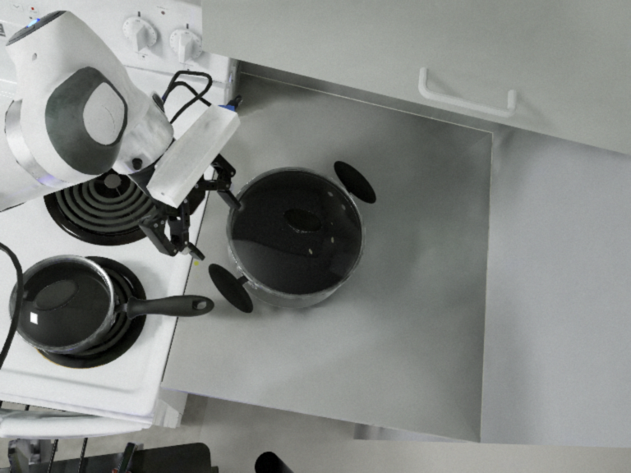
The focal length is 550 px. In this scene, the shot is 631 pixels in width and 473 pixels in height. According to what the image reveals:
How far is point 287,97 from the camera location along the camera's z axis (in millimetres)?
1118

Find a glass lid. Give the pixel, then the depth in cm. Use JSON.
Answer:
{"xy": [269, 238], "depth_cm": 87.0}

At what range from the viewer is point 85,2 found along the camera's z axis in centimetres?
83.2

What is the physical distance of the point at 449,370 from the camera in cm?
98.3

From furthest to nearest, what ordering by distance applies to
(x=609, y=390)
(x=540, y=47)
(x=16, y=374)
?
(x=16, y=374) → (x=609, y=390) → (x=540, y=47)

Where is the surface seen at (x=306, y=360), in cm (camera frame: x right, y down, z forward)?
(-1.5, 21.5, 94.4)

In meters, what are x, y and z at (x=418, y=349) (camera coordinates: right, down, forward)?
(0.186, 0.204, 0.987)

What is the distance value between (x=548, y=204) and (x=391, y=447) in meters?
1.194

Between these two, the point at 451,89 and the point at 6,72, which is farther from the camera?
the point at 6,72

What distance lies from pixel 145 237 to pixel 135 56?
0.308 meters

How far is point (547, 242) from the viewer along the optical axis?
2.856ft

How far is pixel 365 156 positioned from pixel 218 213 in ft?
1.043

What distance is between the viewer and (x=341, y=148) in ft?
3.608

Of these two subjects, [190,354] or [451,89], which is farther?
[190,354]

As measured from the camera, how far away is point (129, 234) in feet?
3.160

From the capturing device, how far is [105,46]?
0.575 m

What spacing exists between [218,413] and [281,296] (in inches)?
40.91

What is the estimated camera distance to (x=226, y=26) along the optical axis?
53.9 centimetres

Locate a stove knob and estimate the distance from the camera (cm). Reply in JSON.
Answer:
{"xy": [193, 44], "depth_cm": 86.3}
